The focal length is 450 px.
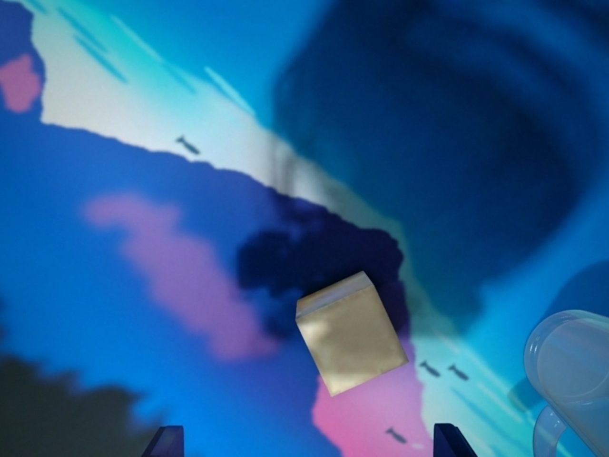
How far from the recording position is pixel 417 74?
0.30 metres

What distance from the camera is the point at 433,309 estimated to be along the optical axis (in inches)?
12.30

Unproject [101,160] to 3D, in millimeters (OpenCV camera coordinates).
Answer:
(-139, -46, 308)

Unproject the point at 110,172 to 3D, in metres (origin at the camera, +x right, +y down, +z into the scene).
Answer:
(-0.133, -0.038, 0.308)

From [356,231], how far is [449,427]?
0.17 meters

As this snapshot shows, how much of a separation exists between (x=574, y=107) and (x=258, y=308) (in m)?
0.25

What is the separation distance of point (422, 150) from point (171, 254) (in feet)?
0.61

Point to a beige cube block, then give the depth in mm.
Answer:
[340,318], 262 mm

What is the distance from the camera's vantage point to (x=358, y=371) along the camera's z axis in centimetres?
26.4

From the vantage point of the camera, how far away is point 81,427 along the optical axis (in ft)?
1.05

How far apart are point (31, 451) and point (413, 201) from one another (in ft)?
1.06

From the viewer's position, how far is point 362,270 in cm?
31.1

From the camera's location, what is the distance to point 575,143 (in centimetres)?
30.4

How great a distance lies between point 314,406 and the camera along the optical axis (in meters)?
0.32

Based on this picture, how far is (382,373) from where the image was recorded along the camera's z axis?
26.4cm
